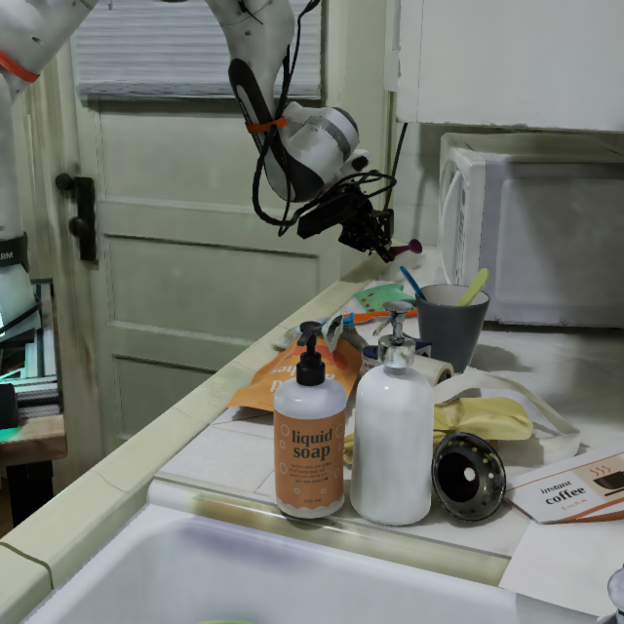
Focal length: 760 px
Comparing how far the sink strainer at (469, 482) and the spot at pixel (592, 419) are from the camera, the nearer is the sink strainer at (469, 482).
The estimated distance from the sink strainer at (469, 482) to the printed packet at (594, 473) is thirteen centimetres.
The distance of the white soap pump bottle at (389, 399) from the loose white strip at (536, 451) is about twenty-five centimetres.
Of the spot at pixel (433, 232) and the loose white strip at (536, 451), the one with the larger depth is the spot at pixel (433, 232).
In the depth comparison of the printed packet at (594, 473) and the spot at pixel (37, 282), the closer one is the printed packet at (594, 473).
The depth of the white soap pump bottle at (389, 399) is sixty-five centimetres.
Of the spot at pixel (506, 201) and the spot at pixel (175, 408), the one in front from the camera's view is the spot at pixel (175, 408).
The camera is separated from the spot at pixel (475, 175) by one hundred ten centimetres.
